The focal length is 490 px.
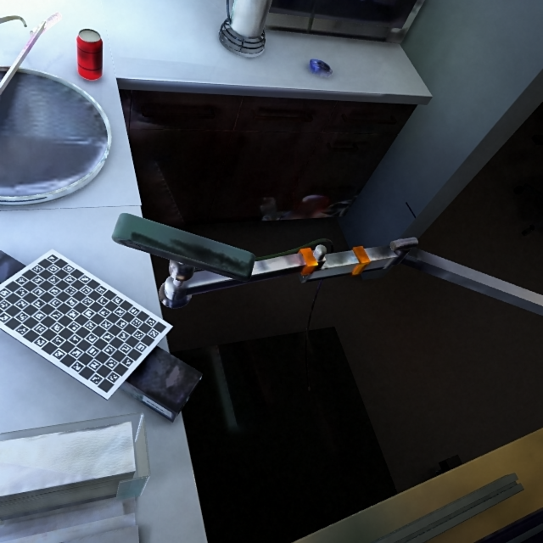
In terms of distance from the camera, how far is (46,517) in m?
0.794

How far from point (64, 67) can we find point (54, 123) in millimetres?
257

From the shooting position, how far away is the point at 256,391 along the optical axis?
1934 millimetres

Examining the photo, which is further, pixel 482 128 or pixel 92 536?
pixel 482 128

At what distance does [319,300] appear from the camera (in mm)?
2268

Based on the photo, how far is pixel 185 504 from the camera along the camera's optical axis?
0.867 meters

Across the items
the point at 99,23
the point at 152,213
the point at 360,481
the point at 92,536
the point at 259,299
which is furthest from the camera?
the point at 259,299

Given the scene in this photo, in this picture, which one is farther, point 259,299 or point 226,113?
point 259,299

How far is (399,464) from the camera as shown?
1.951m

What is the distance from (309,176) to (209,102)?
0.639m

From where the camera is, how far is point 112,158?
1.241m

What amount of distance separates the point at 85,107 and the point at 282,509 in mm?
1453

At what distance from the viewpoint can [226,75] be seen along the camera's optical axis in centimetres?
156.1

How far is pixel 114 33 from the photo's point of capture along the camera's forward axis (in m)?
1.509

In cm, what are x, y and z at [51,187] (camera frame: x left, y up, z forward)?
(50.2, 19.1, 111.0)

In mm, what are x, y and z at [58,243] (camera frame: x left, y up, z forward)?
(467, 63, 1070)

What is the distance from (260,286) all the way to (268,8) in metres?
1.125

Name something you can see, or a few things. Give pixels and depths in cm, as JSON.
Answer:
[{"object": "calibration board", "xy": [64, 312], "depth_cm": 90.7}, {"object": "kitchen roll", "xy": [255, 14], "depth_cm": 154.8}, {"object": "long thin utensil", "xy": [47, 22], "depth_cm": 134.2}, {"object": "red can", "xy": [85, 55], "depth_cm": 129.6}]
